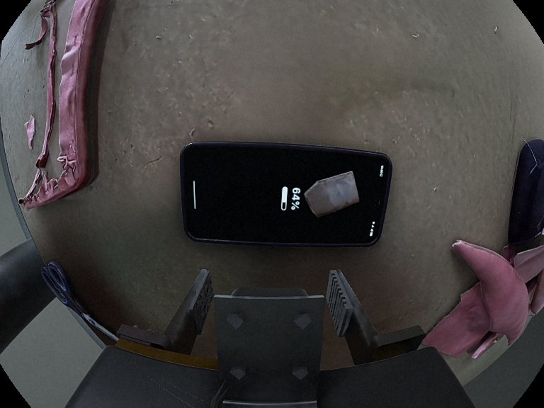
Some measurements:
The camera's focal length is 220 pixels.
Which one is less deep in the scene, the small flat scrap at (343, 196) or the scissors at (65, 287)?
the small flat scrap

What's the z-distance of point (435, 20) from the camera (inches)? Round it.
5 inches

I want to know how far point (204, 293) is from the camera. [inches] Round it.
5 inches

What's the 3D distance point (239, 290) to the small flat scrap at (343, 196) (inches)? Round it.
5 inches

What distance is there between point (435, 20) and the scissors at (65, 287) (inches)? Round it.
23 inches

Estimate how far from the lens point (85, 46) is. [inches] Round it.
4 inches

